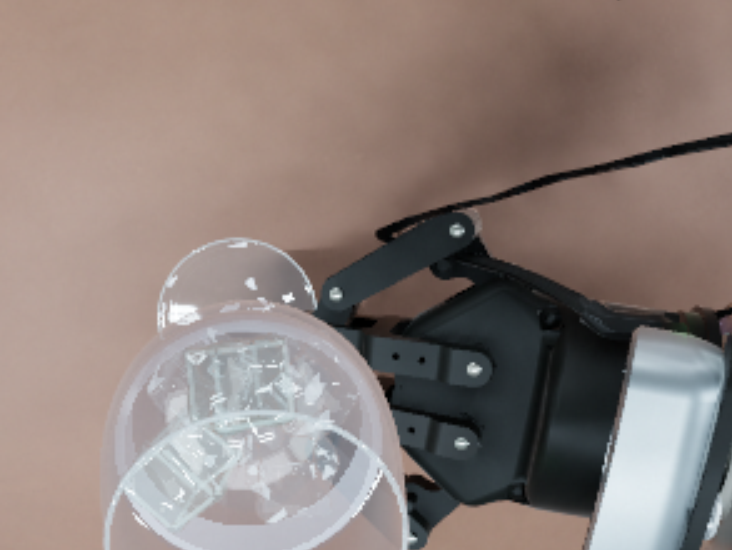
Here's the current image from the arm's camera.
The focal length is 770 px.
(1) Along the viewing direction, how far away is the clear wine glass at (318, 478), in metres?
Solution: 0.204 metres.
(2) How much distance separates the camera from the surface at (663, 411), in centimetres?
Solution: 16.9 centimetres.
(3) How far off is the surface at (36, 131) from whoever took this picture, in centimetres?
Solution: 30.6 centimetres.
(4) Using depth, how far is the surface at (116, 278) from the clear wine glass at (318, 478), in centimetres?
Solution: 16.5 centimetres.
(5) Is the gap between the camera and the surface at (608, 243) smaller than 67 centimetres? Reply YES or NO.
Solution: YES.
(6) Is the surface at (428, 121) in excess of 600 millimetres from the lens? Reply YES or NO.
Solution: NO.
